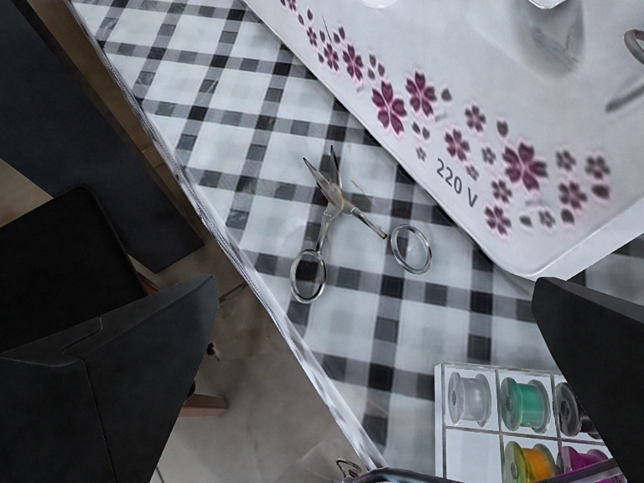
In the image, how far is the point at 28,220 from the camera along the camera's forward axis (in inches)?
23.32

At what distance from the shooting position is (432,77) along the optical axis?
0.158m

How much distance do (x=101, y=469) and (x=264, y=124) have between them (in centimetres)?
19.8

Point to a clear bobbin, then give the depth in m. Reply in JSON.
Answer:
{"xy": [473, 395], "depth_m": 0.155}

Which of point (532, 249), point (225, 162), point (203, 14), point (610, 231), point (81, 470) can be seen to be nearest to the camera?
point (81, 470)

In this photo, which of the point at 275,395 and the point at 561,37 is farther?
the point at 275,395

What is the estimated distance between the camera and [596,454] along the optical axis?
152mm

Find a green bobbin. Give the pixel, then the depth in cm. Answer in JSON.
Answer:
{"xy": [534, 407], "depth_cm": 15.2}

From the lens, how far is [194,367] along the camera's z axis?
9.7 cm

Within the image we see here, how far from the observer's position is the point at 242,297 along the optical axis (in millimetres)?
976

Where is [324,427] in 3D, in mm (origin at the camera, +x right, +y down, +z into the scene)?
(6, 393, 859)

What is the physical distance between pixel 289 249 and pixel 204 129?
9.1 centimetres

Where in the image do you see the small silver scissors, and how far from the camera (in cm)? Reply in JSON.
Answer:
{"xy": [334, 191], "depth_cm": 20.8}

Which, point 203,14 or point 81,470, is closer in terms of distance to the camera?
point 81,470

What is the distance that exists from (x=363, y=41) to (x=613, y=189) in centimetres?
11.7

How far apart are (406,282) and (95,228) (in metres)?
0.536

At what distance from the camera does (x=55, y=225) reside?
1.929 feet

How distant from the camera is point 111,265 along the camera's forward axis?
1.838 feet

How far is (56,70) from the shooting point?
498 mm

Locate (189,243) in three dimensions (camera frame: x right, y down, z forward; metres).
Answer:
(-0.320, 0.005, 0.984)
